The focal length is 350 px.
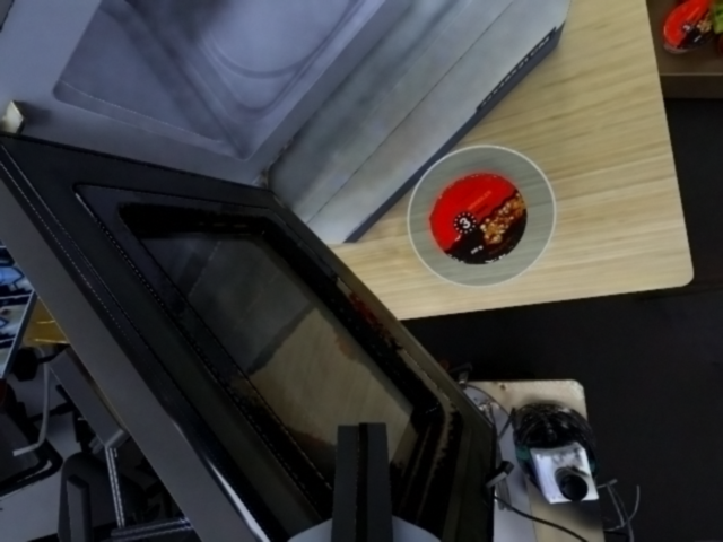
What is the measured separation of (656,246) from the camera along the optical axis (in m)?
0.532

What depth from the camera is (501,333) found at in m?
1.369

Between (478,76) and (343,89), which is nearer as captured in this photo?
(343,89)

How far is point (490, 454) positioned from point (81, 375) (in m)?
0.584

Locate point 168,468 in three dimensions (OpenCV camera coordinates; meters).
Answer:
(-0.080, 0.082, 0.143)

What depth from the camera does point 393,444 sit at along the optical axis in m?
0.242

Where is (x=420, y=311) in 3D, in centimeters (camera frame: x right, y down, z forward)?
(11.6, 7.8, 67.6)

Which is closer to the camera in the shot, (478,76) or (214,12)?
(214,12)

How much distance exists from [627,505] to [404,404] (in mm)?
1520

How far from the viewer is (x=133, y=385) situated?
147 mm

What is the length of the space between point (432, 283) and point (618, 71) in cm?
44.2

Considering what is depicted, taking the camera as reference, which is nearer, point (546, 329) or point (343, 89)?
point (343, 89)

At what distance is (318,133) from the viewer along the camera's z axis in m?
0.382

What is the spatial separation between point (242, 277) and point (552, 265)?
1.722ft

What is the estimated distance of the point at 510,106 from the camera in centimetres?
59.1

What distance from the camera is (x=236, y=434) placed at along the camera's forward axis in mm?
148

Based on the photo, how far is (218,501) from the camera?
0.441 ft
